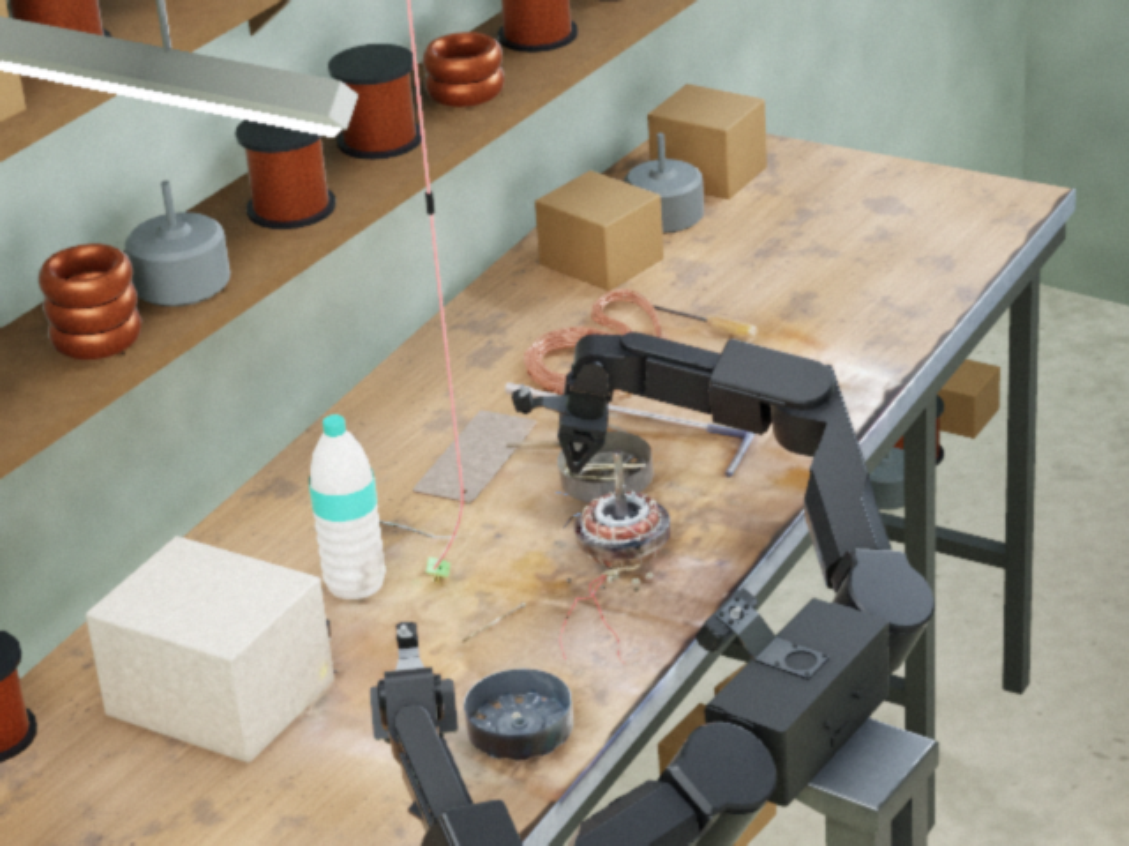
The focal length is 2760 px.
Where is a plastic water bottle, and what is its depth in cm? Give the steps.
Position in the image: (332, 478)
Endpoints: (315, 519), (377, 511)
Size in pixels = √((377 − 315)² + (519 − 511)²) = 63 px
Actual size ≈ 8.5 cm
Depth = focal length × actual size / size in pixels = 2760 × 8.5 / 63 = 372.4 cm
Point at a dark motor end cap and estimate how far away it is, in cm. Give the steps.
Position in the image: (554, 718)
Endpoints: (465, 720), (572, 708)
Size in pixels = √((572 − 465)² + (720 − 708)²) = 108 px
Actual size ≈ 13.8 cm
Depth = focal length × actual size / size in pixels = 2760 × 13.8 / 108 = 352.7 cm
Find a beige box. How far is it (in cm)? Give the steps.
Position in the image: (205, 679)
Endpoints: (93, 607), (328, 685)
Size in pixels = √((328 − 93)² + (685 − 607)²) = 248 px
Actual size ≈ 33.2 cm
Depth = focal length × actual size / size in pixels = 2760 × 33.2 / 248 = 369.5 cm
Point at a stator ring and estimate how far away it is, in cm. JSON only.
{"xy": [635, 538], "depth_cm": 386.7}
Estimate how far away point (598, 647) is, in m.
3.751
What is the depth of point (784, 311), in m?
4.482
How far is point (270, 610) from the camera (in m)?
3.580
